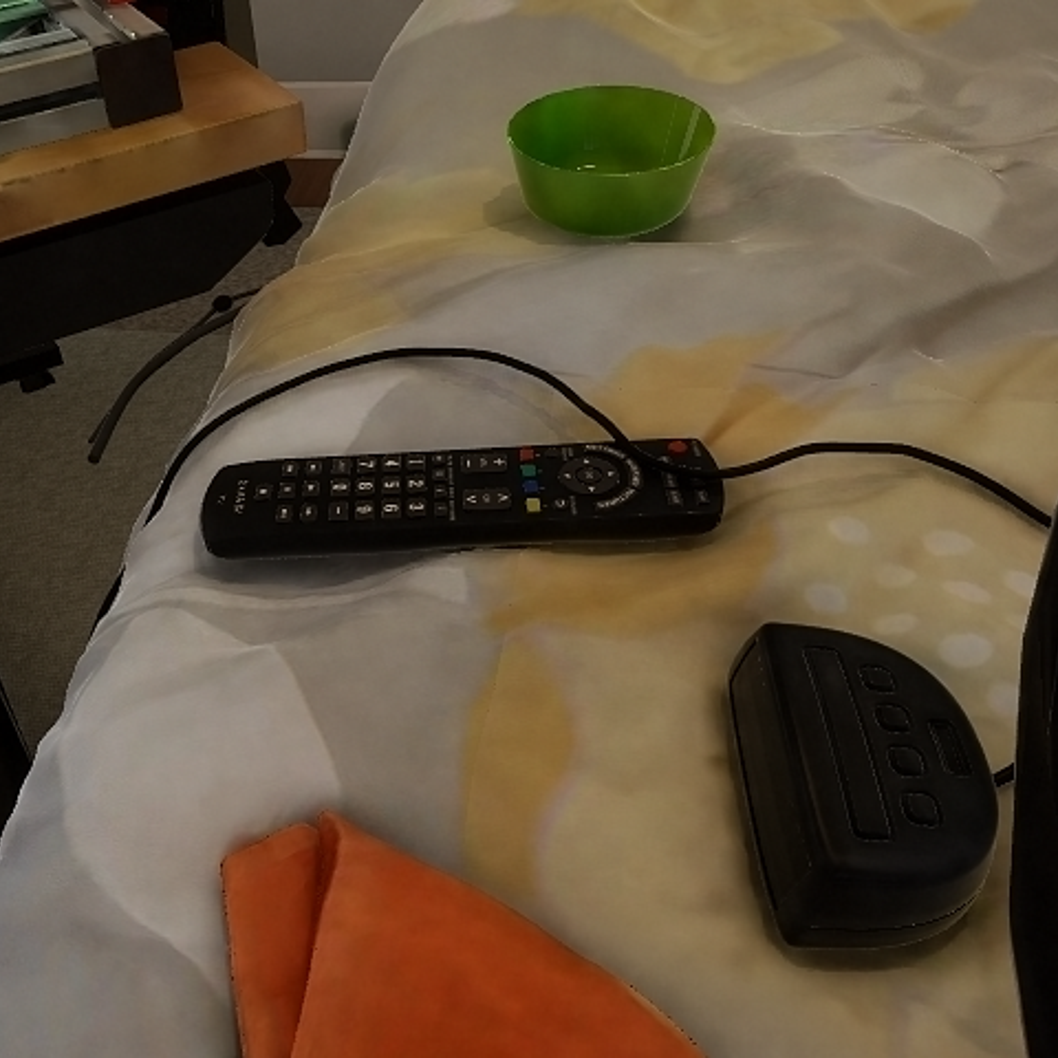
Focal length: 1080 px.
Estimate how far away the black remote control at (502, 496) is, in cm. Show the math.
True span ≈ 21.2 cm
Edge pixels: (201, 511), (722, 486)
Apparent span = √((722 − 201)² + (511 − 486)²) = 522 px
Distance = focal length × true span / apparent span = 1080 × 21.2 / 522 = 43.9 cm
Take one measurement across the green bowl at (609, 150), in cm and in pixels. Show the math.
True span ≈ 10.6 cm
Edge pixels: (513, 162), (705, 162)
Apparent span = 705 − 513 = 192 px
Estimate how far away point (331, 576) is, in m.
0.45
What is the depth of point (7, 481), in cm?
155.6
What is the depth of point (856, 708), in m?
0.33
